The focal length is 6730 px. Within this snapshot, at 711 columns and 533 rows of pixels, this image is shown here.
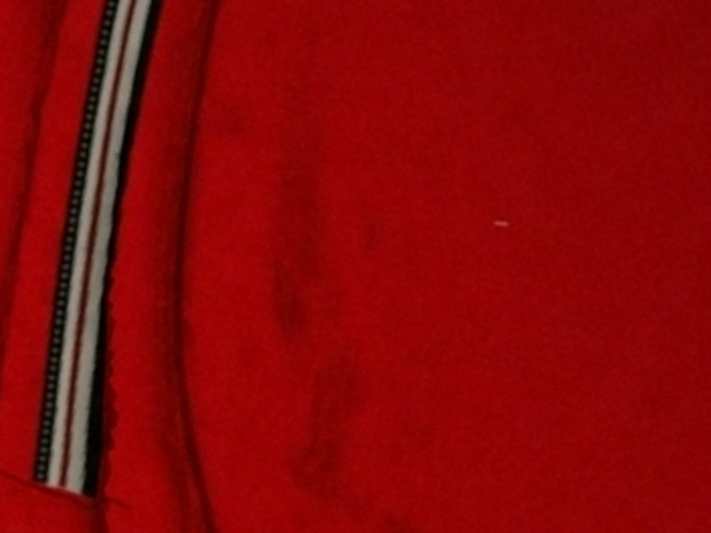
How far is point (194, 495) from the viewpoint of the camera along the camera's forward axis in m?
1.62

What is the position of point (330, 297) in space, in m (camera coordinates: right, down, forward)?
(-0.006, 0.008, 1.651)

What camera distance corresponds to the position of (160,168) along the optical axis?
1655 mm

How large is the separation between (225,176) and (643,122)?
11.0cm

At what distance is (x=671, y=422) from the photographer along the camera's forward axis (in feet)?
5.46

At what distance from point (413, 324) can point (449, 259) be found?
20 mm

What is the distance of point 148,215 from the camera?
164.7cm

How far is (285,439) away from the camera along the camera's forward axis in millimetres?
1634

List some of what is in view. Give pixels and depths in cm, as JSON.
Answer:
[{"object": "red folded garment", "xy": [352, 315], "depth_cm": 164.9}]

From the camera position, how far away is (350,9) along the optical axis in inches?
65.94

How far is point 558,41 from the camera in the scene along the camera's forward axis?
5.534ft

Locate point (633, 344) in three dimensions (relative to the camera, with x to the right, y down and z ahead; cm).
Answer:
(6.9, 1.9, 166.7)

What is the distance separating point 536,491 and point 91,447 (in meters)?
0.11

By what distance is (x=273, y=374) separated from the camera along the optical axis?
1.64 meters
